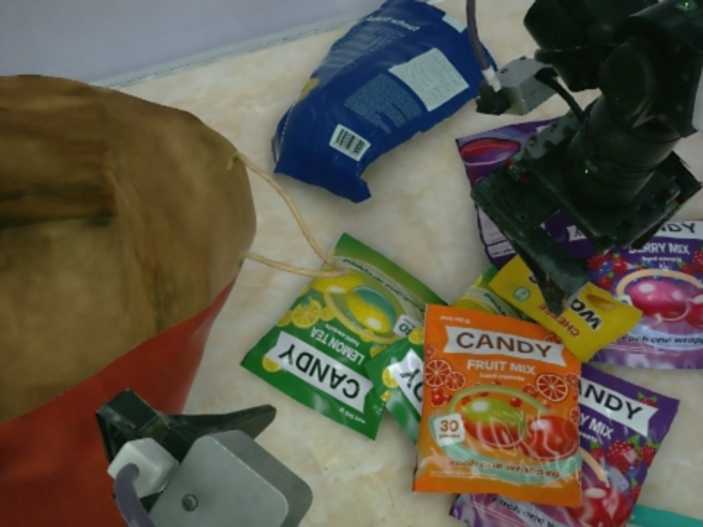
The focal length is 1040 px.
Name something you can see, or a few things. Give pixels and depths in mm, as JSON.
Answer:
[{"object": "blue bag", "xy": [361, 90], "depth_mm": 932}, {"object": "green snack bag", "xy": [399, 368], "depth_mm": 838}, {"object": "orange snack bag", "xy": [486, 371], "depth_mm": 816}]

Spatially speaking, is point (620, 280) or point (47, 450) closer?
point (47, 450)

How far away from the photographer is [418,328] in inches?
33.64

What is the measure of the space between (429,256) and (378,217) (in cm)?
6.1

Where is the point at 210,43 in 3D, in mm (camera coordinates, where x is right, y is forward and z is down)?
(-146, 1078, -228)

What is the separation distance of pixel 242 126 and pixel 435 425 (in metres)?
0.360

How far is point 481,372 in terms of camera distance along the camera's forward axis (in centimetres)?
81.6

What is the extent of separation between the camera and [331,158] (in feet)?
3.001

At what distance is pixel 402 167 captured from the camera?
978 mm

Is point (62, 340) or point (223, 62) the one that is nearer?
point (62, 340)

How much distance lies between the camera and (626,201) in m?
0.705

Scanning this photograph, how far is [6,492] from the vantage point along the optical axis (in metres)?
0.616

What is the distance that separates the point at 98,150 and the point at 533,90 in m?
0.338

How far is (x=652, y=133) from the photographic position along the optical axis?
621 millimetres

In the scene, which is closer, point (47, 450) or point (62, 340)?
point (47, 450)

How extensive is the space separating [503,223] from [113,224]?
374mm

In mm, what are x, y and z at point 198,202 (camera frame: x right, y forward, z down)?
(-108, 738, -43)

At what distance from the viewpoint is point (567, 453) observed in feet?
2.597
